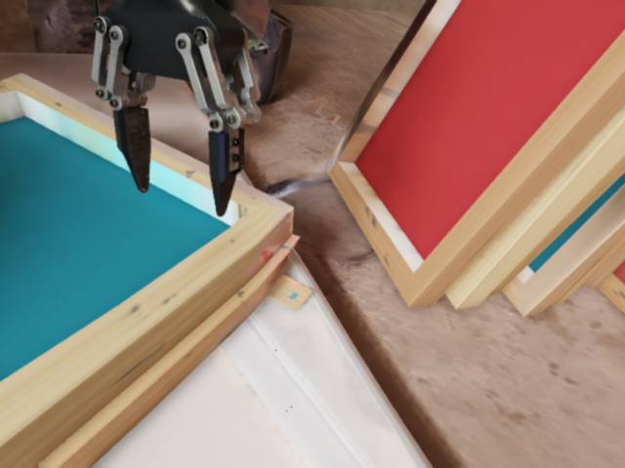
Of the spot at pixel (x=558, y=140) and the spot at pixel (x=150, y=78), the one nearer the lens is the spot at pixel (x=150, y=78).
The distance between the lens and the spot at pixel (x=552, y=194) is 0.493 metres.
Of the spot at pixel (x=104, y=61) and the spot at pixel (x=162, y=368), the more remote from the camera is the spot at pixel (x=162, y=368).
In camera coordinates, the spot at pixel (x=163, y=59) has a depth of 0.258 metres.
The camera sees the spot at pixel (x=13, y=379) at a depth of 0.263 metres.
